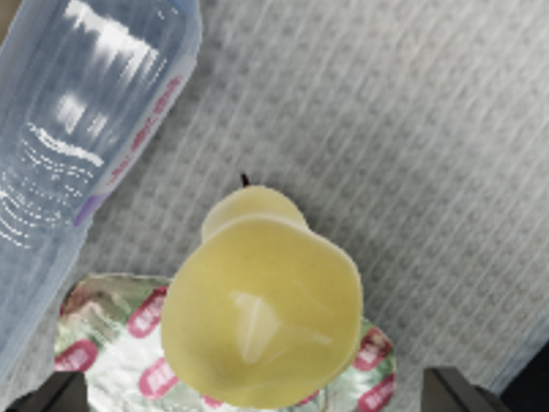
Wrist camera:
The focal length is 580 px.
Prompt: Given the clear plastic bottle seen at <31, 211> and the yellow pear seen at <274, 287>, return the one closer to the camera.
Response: yellow pear

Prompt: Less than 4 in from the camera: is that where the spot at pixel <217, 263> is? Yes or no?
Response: no

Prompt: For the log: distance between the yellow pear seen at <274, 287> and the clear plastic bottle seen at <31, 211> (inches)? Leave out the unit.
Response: 3.7

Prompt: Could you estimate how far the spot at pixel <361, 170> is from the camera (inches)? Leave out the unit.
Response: 10.4

